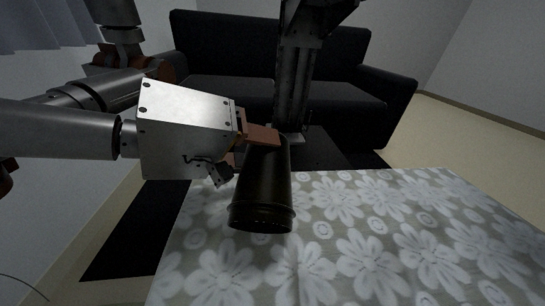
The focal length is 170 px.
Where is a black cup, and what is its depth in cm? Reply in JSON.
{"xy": [265, 193], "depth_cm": 20.0}
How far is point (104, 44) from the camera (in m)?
0.355
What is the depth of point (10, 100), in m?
0.140
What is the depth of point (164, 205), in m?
0.914
